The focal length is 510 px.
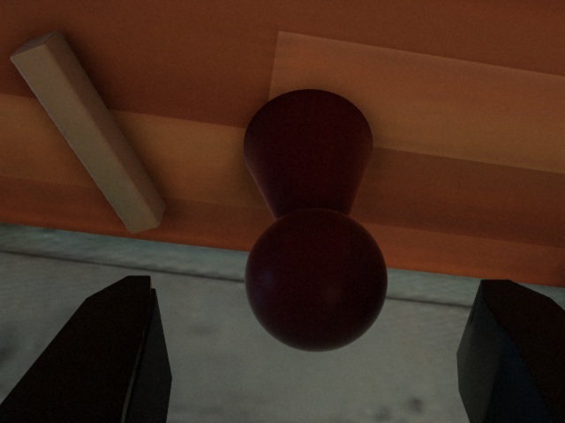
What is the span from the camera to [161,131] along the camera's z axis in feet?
0.505

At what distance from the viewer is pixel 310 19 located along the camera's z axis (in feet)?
0.437

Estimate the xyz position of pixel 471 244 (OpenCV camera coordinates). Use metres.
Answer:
(0.067, 0.012, 0.181)

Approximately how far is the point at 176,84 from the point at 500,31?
0.292 ft

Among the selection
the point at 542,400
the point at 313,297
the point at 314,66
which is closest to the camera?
the point at 542,400

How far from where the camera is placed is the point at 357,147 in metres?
0.140

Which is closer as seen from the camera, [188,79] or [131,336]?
[131,336]

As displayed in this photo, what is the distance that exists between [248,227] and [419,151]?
0.062 m

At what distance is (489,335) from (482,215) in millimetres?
101

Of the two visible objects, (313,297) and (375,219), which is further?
(375,219)

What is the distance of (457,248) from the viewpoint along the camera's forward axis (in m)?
0.182

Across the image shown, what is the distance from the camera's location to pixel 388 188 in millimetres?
166

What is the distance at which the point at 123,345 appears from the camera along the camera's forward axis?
73mm

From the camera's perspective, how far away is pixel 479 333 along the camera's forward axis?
0.084m

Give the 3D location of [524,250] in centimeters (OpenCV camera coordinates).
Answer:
(8.6, 1.4, 18.2)

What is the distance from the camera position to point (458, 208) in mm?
171
